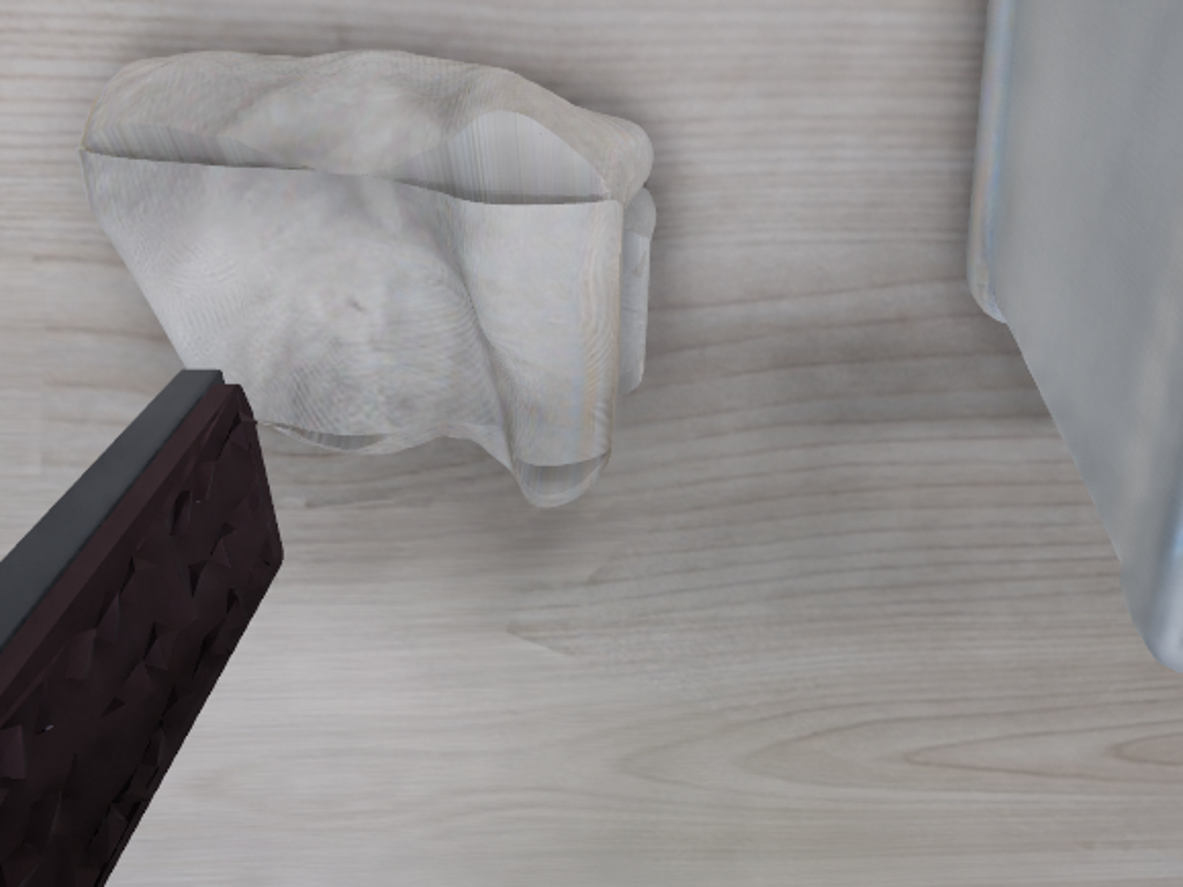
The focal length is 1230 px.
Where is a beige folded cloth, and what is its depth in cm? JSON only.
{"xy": [452, 295], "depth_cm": 18.7}
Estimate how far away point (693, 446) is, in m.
0.244
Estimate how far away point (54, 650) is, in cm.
7.8
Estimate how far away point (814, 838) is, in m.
0.303
